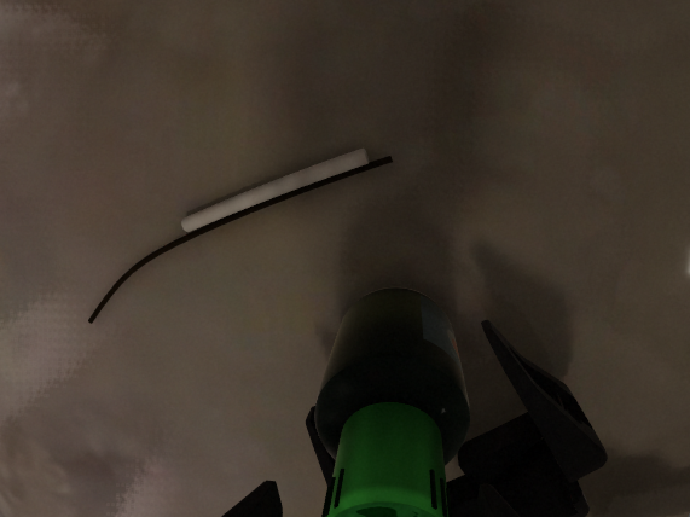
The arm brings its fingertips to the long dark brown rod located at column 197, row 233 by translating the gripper 4 in left, 2 in up and 5 in forward.
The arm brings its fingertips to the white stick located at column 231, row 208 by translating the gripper 3 in left, 3 in up and 5 in forward.
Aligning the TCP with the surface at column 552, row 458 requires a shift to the right.
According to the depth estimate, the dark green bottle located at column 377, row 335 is 7 in from the camera.
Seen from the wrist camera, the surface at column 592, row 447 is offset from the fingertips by 3 in right.
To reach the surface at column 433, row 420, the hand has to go right.
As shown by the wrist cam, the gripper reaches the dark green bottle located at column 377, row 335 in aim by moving up.
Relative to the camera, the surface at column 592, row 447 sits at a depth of 6 in.
